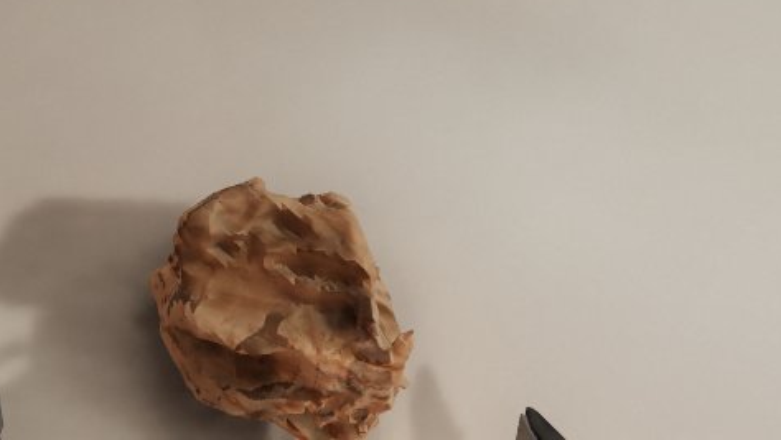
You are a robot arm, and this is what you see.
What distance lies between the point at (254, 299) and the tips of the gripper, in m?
approx. 0.019 metres
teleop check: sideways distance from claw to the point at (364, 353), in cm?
1.7 centimetres right
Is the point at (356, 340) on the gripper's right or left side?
right
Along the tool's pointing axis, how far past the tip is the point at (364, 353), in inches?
approx. 0.3 inches
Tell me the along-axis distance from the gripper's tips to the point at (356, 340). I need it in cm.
approx. 1.0 centimetres
